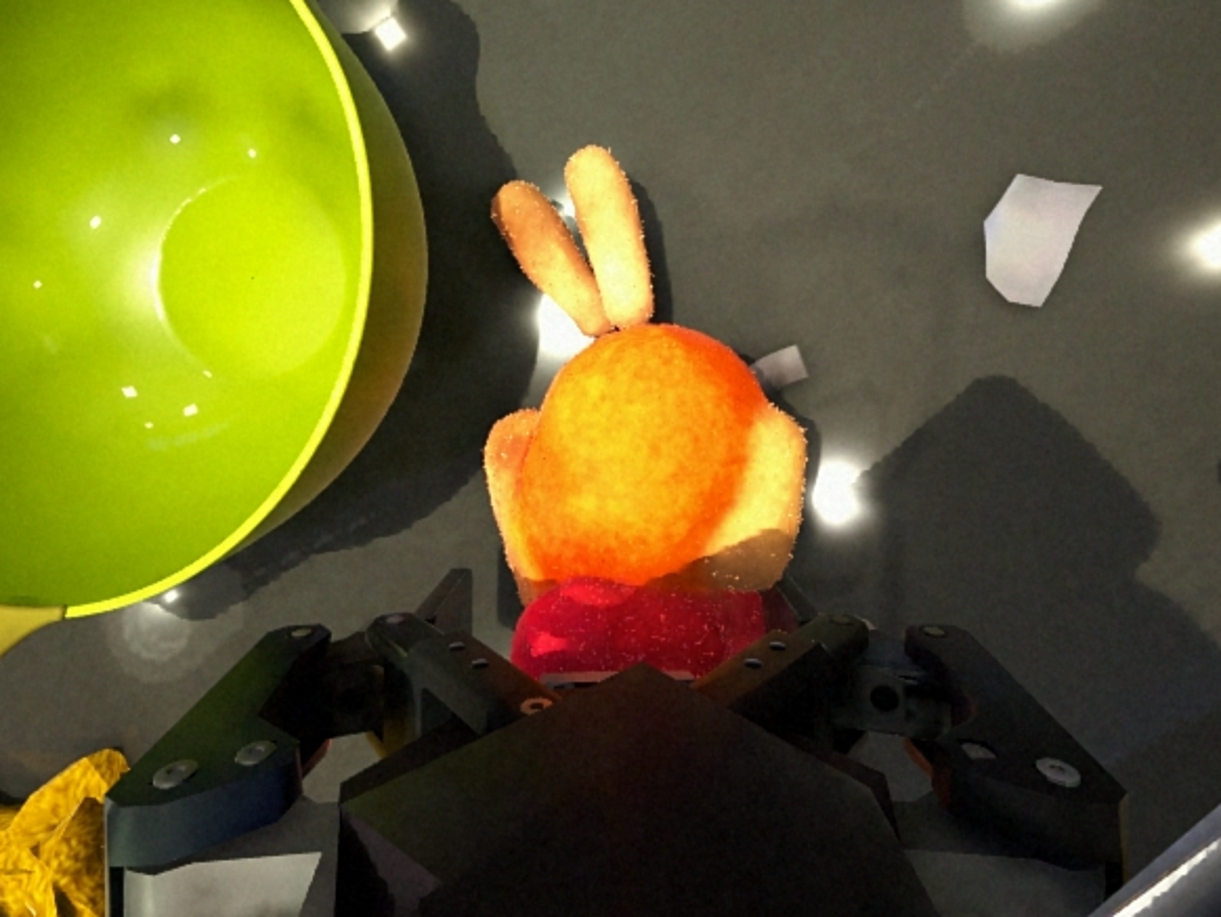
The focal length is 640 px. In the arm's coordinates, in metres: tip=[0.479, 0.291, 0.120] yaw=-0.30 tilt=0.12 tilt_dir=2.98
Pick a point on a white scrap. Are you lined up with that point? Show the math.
White scrap: pixel (1041, 250)
Going straight down, the gripper lands at: (626, 562)
Gap right in the image ≈ 0.137 m
Gap up in the image ≈ 0.108 m
Image right, in the arm's axes = (cos(yaw), sin(yaw)) = (cos(-0.30), sin(-0.30)) = (0.955, -0.296)
Image up, in the arm's axes = (-sin(yaw), cos(yaw)) = (0.296, 0.955)
Move = gap right × image right + gap up × image up = 0.137 × (0.955, -0.296) + 0.108 × (0.296, 0.955) = (0.163, 0.063) m
Goal = tip + move = (0.479, 0.291) + (0.163, 0.063) = (0.642, 0.354) m
Distance to move = √(0.163² + 0.063²) = 0.175 m
Lined up (within 0.02 m)? 0.175 ≥ 0.02, so no
